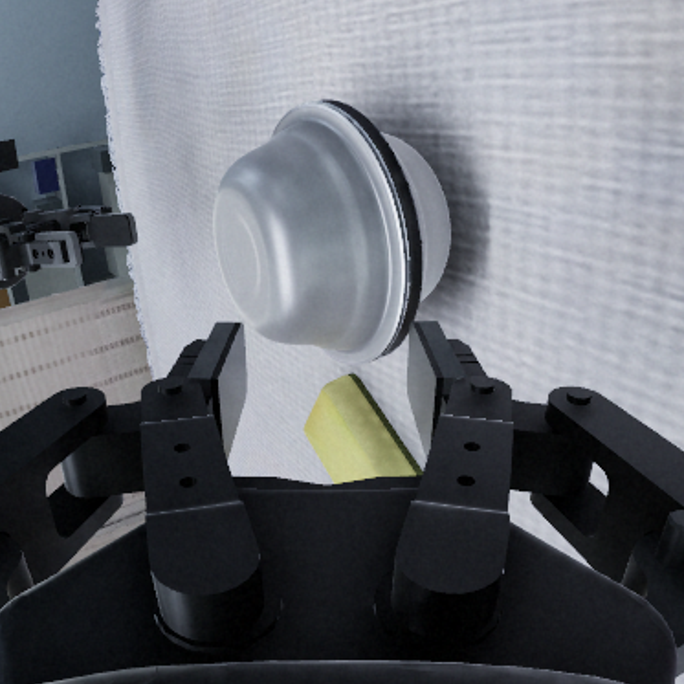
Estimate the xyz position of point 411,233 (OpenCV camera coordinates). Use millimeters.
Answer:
(30, -45, 253)

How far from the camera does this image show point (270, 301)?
263mm

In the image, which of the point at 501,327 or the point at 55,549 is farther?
the point at 501,327

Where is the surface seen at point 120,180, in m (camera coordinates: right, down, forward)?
(-0.345, -0.246, 0.876)

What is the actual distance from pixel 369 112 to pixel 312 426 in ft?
0.733

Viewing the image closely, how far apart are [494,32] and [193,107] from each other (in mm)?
382

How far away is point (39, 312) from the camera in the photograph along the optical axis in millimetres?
995

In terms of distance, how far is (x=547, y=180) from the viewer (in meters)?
0.236

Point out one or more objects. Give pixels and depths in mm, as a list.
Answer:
- steel bowl (279,244): 246 mm

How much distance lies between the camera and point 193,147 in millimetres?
565

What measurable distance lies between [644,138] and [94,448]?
19.9 centimetres

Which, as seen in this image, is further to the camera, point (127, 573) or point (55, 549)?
point (55, 549)

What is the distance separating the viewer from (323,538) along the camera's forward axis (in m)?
0.078

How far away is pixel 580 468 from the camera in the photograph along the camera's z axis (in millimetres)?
111

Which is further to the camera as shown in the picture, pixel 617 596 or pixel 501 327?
pixel 501 327

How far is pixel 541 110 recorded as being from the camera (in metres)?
0.226

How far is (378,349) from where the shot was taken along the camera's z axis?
282mm

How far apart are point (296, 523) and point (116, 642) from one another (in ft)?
0.098
